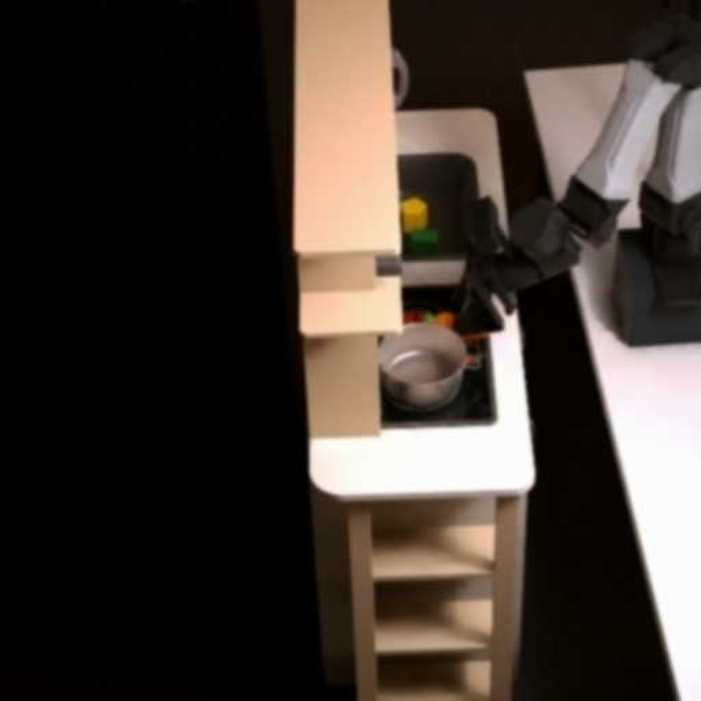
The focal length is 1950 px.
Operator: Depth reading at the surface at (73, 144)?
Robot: 3.97 m
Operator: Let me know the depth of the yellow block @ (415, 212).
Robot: 2.97 m
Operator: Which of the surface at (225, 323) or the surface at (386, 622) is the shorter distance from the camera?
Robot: the surface at (386, 622)
